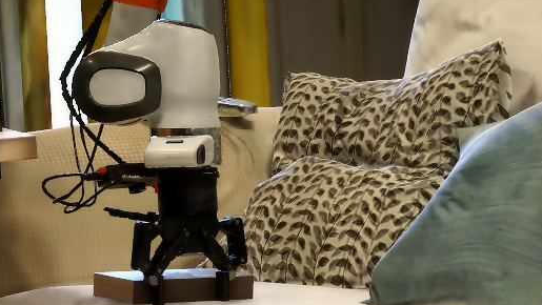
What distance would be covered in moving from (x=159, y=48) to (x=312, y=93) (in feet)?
1.730

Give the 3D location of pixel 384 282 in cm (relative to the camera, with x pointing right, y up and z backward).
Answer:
(13.6, -15.6, -338.7)

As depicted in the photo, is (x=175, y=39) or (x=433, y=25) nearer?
(x=175, y=39)

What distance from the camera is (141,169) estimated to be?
347.5cm

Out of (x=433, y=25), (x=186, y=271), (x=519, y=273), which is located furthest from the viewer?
(x=433, y=25)

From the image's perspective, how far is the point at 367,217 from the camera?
11.784ft

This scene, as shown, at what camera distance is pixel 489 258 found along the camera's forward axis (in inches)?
128.56

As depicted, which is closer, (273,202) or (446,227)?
(446,227)

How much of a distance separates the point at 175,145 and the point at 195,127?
42 mm

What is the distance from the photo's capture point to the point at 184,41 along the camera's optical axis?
3.408 meters

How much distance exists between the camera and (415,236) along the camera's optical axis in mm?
3399

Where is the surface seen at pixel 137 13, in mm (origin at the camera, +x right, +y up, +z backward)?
(-166, 174, -3520)

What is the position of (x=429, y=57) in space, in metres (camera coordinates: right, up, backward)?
(0.219, 0.131, -3.899)

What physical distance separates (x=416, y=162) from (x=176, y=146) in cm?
40.4

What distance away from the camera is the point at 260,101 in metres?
4.361

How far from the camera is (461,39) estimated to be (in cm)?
383.2

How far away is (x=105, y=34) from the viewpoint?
4735 mm

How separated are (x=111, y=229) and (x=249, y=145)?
0.255m

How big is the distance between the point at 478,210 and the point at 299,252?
38.6 cm

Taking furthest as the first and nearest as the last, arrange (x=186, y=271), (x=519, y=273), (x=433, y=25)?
1. (x=433, y=25)
2. (x=186, y=271)
3. (x=519, y=273)

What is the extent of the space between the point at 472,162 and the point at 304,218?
1.077 feet

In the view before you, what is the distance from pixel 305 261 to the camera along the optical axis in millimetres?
3628
